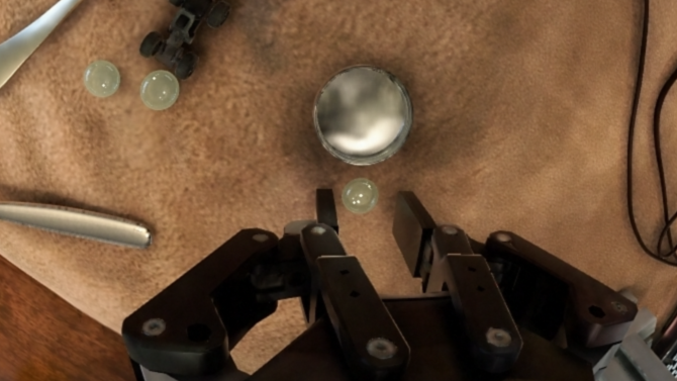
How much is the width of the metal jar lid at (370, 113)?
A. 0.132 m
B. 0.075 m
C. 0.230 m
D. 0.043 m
D.
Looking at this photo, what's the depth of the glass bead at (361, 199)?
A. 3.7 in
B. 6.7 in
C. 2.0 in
B.
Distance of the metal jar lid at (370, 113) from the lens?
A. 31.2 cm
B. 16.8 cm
B.
